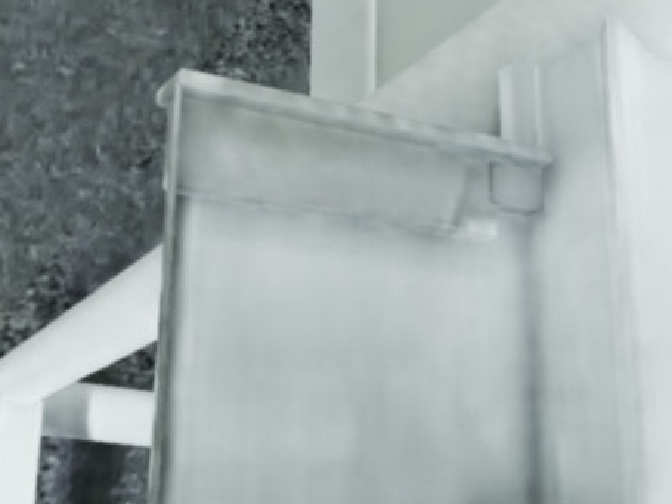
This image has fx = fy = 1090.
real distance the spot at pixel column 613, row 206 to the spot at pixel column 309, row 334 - 56 mm
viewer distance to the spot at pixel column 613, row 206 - 186 mm
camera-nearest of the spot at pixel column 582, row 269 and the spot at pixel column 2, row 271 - The spot at pixel column 582, row 269
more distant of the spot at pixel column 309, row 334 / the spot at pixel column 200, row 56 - The spot at pixel column 200, row 56
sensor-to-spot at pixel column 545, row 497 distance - 190 mm
